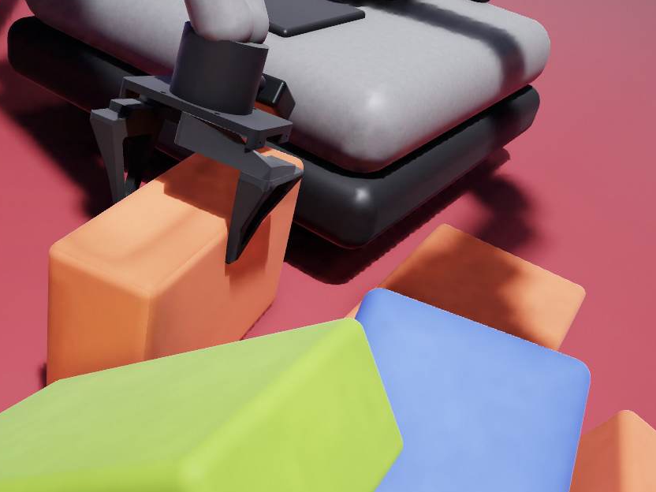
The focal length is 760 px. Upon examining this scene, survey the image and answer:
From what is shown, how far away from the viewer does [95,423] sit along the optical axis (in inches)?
13.40

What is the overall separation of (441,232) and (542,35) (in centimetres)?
37.6

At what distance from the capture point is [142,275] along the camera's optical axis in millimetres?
441

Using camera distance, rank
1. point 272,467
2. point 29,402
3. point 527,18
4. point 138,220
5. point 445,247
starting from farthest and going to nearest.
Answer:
point 527,18, point 445,247, point 138,220, point 29,402, point 272,467

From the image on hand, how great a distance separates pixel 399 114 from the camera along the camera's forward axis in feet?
2.121

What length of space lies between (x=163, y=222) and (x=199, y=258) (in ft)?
0.123

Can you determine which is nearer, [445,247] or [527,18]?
[445,247]

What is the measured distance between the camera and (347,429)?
0.336m

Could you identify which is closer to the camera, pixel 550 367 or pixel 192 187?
pixel 550 367

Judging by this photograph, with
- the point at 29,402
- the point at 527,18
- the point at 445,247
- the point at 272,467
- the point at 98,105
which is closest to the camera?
the point at 272,467

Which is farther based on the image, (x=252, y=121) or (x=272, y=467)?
(x=252, y=121)

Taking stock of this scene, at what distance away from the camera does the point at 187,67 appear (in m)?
0.478

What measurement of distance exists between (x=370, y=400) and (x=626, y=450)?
179 millimetres

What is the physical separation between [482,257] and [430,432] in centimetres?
29.3

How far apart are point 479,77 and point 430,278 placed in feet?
0.837

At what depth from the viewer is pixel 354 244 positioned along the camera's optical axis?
68.5 centimetres

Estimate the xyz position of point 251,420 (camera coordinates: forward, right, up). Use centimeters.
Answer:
(28.2, -2.8, -6.5)

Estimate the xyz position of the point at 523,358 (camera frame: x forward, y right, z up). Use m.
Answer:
(0.461, 0.119, -0.068)

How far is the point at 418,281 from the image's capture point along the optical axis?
2.083 ft

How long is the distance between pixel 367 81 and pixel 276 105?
11.5 centimetres

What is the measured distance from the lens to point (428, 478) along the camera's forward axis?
0.411 meters

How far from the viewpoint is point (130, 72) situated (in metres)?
0.770

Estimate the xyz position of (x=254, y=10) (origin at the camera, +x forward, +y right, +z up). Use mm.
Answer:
(486, -47, 152)
